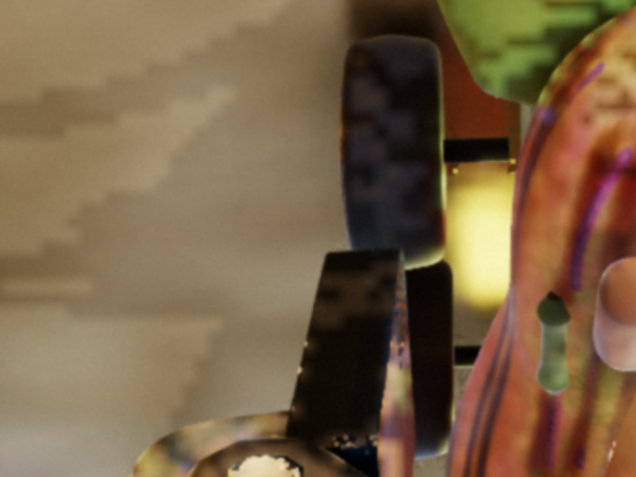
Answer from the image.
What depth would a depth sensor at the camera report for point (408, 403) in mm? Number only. 157
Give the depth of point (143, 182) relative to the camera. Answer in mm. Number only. 232
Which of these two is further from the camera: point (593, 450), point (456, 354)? point (456, 354)
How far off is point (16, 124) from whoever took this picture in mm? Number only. 223
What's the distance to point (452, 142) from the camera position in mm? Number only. 202
